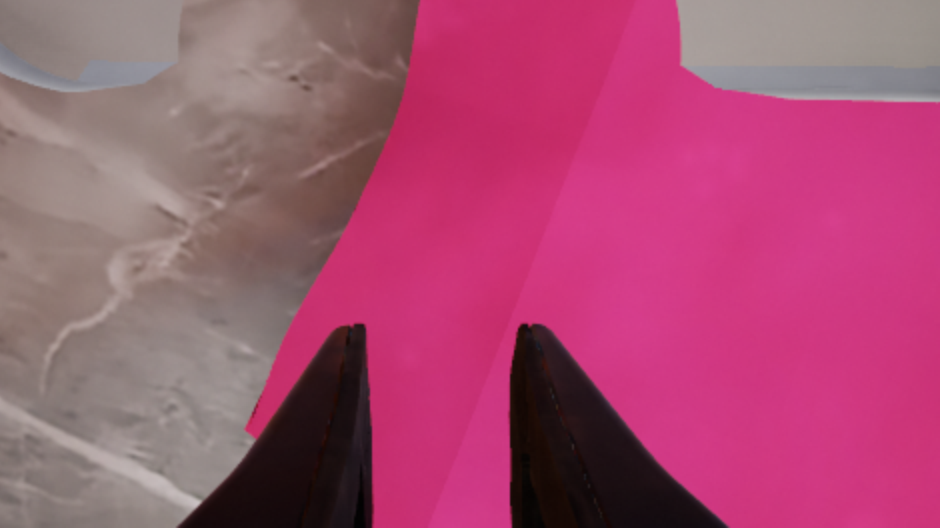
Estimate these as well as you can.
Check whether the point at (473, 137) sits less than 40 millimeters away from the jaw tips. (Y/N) N
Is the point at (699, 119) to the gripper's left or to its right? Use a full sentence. To bring the tool in line with the point at (699, 119), nudge it right.
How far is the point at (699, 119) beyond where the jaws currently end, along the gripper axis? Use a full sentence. In the pointing direction, the distance still to close between the jaws and the point at (699, 119) is 83 millimeters.
